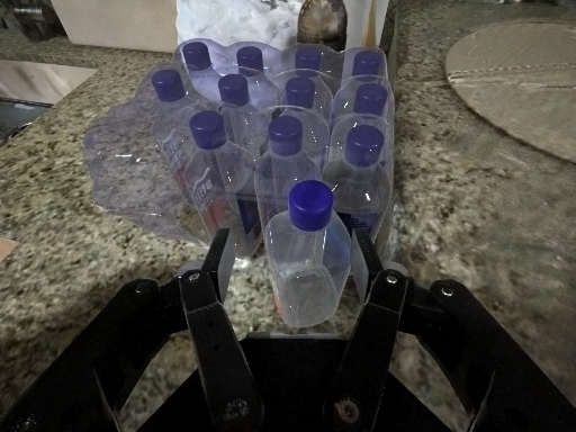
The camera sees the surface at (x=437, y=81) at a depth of 378 millimetres.
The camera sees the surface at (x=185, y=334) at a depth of 302 millimetres.
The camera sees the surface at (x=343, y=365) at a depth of 75 millimetres.
